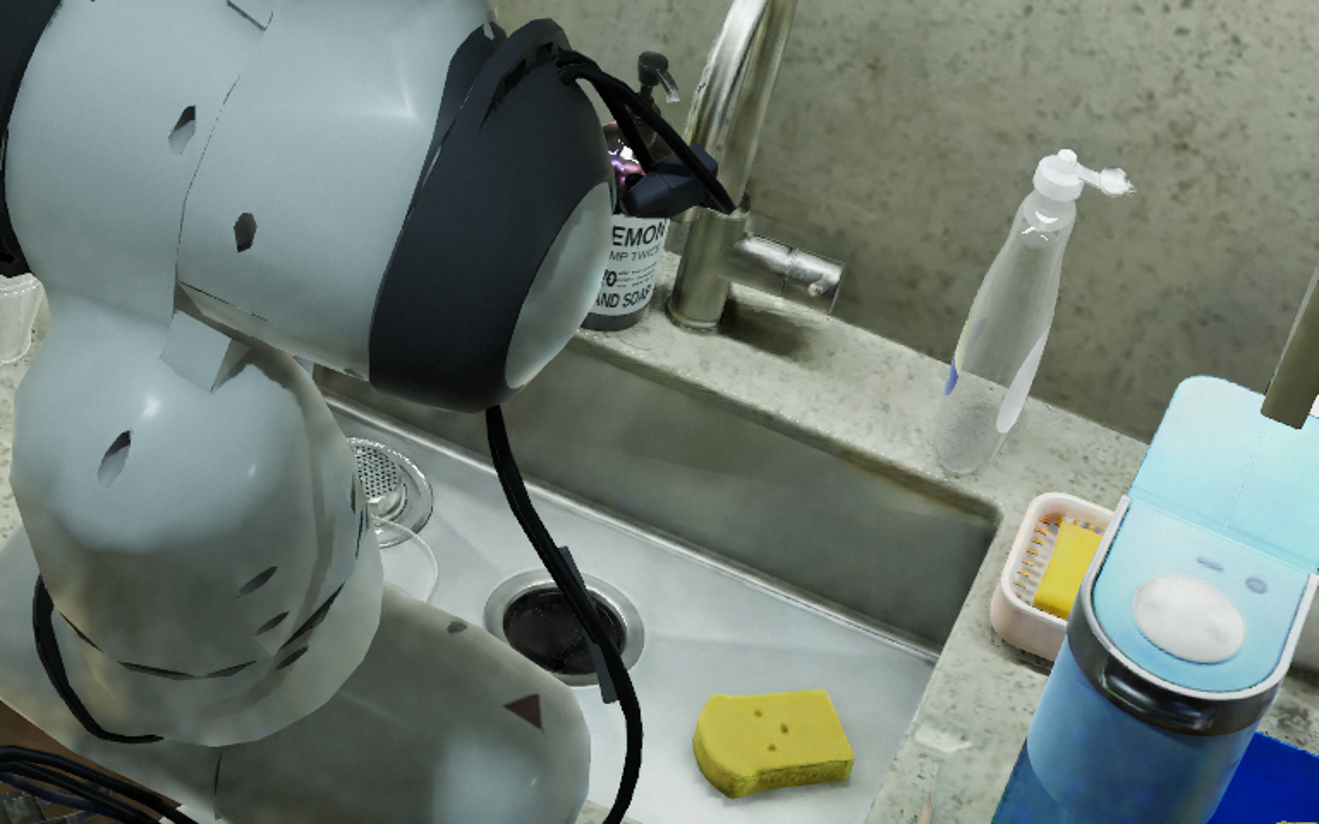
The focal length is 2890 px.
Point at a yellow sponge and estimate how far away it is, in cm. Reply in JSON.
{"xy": [792, 751], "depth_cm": 197.0}
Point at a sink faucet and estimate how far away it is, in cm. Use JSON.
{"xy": [710, 251], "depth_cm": 202.6}
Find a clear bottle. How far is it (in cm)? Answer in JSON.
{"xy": [1002, 371], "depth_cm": 194.0}
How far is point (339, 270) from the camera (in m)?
0.835
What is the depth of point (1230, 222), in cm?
194.6
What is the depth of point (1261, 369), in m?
2.004
